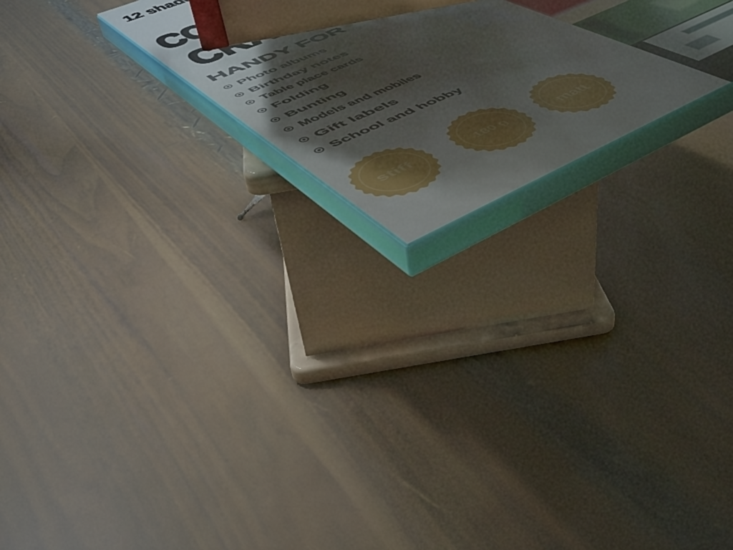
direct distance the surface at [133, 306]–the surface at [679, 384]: 0.273 m.
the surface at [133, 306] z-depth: 0.471 m.
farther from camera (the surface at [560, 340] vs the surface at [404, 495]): The surface at [560, 340].
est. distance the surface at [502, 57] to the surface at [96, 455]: 0.242 m.
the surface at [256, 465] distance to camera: 0.372 m.
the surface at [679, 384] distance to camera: 0.379 m.
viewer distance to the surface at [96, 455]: 0.388 m.
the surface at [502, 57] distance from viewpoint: 0.363 m.
